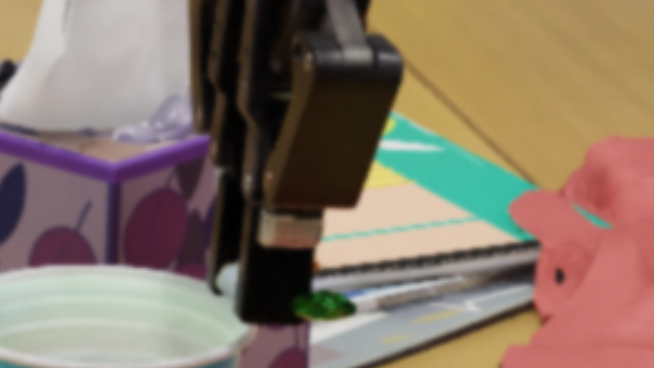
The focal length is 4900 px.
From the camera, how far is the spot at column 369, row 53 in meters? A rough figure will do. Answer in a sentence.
The camera is 1.4 meters from the spot at column 369, row 53.
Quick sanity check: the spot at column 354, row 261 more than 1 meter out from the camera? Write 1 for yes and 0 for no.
1
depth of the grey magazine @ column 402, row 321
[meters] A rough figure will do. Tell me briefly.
That's 1.9 meters.
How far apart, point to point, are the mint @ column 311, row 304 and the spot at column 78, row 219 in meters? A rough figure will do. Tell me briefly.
roughly 0.2 meters
